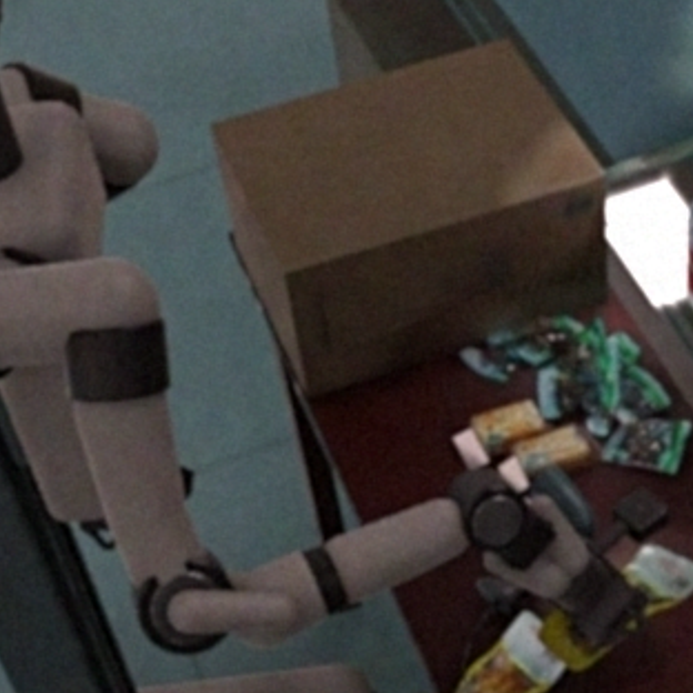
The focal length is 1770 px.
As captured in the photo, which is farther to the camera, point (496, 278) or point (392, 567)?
point (496, 278)

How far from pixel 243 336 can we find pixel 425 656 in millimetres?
1567

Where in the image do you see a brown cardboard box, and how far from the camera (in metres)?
[332, 205], 2.082 metres

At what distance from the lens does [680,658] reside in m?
1.813

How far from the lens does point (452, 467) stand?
2.042 m

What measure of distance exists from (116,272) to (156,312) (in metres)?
0.047

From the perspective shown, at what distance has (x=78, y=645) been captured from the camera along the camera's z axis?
2.058 meters

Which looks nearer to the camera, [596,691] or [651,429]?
[596,691]

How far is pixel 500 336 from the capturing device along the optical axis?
215.3cm

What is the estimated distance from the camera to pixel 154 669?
2.842 m

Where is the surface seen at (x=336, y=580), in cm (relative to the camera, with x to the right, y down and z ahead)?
(-0.9, 20.6, 155.0)

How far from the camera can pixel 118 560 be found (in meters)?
3.014

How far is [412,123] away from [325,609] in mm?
798

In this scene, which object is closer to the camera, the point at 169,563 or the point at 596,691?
the point at 169,563

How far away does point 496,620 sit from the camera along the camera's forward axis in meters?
1.879

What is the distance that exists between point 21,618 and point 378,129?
71.8 cm

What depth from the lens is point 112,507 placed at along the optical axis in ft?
4.966

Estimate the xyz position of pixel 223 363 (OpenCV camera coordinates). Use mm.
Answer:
(-229, 32, 3319)
